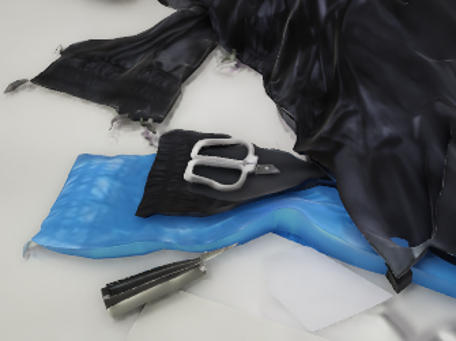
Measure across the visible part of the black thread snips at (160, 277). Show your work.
Actual size ≈ 11.1 cm
Endpoints: (104, 303), (238, 243)
Apparent size = √((238 - 104)² + (303 - 243)²) = 147 px
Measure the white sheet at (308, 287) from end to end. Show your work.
Actual size ≈ 9.0 cm
Endpoints: (261, 260), (354, 315)
Apparent size = √((354 - 261)² + (315 - 260)²) = 108 px
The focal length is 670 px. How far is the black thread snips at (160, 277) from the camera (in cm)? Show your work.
Distance from the camera = focal length · actual size / apparent size = 670 · 11.1 / 147 = 50.6 cm
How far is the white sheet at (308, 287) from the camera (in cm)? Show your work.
Distance from the camera = focal length · actual size / apparent size = 670 · 9.0 / 108 = 55.8 cm
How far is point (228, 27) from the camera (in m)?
0.737
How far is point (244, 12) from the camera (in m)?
0.728
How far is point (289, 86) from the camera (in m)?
0.651
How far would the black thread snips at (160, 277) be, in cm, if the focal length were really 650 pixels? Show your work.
Distance from the camera = focal length · actual size / apparent size = 650 · 11.1 / 147 = 49.1 cm
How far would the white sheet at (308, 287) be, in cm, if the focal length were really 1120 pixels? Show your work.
Distance from the camera = focal length · actual size / apparent size = 1120 · 9.0 / 108 = 93.3 cm
